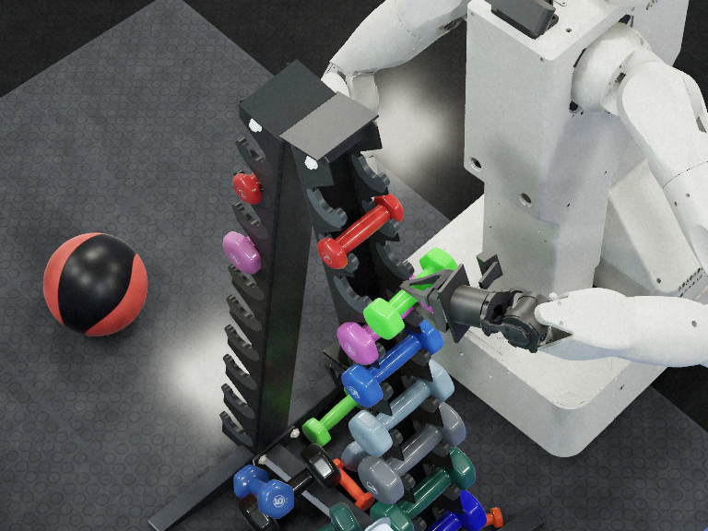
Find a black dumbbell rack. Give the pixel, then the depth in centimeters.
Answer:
(312, 148), 239.6 centimeters

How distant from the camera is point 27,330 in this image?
3.776 m

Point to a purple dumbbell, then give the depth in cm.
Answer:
(236,246), 276.3 cm

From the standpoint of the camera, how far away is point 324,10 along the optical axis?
4332mm

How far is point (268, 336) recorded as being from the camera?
3.016 metres

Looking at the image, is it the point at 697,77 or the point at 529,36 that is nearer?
the point at 529,36

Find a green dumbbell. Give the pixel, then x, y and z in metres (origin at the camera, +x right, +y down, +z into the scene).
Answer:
(381, 312), at (0.040, 0.070, 2.508)

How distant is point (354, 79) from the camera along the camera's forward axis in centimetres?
325.2

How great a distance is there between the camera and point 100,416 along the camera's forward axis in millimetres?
3636

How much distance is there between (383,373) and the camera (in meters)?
2.745

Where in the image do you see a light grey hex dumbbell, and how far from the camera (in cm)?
(371, 427), 279.6 cm

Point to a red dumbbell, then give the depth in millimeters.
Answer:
(394, 208), 2561 millimeters

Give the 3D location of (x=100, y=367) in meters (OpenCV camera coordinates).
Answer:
(-0.553, 0.222, 3.710)

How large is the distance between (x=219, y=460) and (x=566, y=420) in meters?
0.736

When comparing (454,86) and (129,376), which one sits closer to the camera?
(129,376)

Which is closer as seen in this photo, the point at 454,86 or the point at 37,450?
the point at 37,450

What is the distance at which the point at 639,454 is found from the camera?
11.586 feet

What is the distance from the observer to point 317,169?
2.423m

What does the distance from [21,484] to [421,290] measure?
1.366 m

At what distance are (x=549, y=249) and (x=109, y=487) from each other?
1.058 metres

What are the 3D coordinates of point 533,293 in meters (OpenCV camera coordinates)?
(0.257, 0.040, 2.437)

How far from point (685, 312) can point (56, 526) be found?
1.523 metres
